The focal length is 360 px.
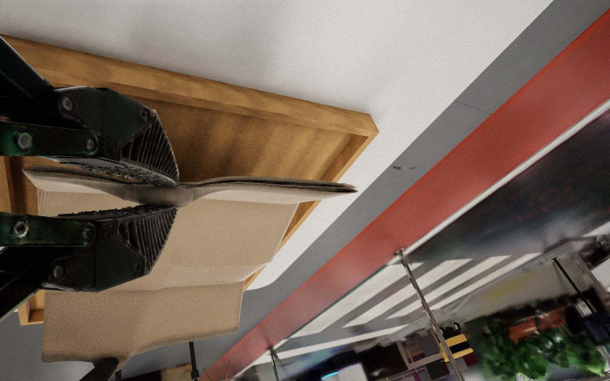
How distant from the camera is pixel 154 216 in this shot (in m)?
0.16

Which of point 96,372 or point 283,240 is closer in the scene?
point 96,372

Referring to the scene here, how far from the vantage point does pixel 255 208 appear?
32.6cm

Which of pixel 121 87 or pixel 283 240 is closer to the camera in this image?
pixel 121 87

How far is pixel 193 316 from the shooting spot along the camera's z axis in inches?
17.09

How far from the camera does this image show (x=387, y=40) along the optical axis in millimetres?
298

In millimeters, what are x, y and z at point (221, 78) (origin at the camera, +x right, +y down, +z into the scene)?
(-65, -87, 281)

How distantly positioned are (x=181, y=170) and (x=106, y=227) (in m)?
0.22

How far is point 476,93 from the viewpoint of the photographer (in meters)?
1.73

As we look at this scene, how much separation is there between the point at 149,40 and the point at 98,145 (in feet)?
0.49

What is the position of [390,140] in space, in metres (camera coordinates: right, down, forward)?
(0.098, -0.058, 0.415)

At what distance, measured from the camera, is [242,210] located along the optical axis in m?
0.32

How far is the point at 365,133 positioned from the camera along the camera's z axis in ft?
1.15

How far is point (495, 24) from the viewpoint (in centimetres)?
31.7

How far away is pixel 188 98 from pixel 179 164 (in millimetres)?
94

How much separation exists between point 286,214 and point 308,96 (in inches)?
4.39

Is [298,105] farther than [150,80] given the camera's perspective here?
Yes
